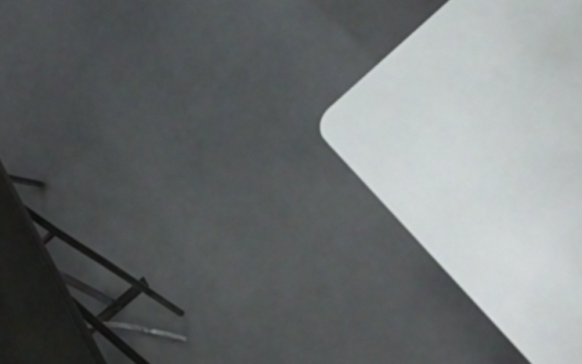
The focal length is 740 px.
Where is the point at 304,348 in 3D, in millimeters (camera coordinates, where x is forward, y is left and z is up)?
(1860, -34, -419)

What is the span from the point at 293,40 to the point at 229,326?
34.41 inches

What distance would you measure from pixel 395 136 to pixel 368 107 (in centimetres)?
7.0

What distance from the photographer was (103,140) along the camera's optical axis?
7.859 feet

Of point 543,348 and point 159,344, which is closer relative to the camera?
point 543,348

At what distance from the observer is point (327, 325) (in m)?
1.858

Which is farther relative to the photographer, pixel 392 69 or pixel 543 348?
pixel 392 69

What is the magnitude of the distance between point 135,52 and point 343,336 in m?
1.225

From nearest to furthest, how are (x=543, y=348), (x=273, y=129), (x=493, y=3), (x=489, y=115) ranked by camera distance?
(x=543, y=348) → (x=489, y=115) → (x=493, y=3) → (x=273, y=129)

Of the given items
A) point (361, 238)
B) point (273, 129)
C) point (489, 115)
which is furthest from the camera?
point (273, 129)

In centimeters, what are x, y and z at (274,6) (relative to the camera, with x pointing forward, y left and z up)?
(233.1, 5.0, 54.6)

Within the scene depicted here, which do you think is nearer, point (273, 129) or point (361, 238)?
point (361, 238)

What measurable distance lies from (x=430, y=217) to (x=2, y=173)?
0.876 meters

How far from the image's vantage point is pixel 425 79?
1107mm

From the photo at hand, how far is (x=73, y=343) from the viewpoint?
1.242 meters

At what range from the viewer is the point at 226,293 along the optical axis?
2.009 meters

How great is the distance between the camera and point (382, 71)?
1.144 metres

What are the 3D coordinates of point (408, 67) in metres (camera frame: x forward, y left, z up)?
(1.128, -0.180, 0.175)

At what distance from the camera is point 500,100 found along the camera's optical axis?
3.427ft

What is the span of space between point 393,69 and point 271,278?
963 millimetres

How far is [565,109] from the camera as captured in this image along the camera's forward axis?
998mm

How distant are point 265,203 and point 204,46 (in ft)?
2.018

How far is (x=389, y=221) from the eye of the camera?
189.9 centimetres
